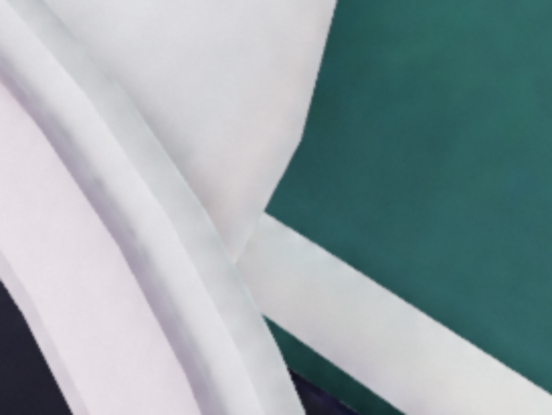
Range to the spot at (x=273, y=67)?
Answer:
110 mm.
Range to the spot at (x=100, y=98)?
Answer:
98 mm.
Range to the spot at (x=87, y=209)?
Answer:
98 mm.
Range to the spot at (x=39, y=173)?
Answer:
97 mm.
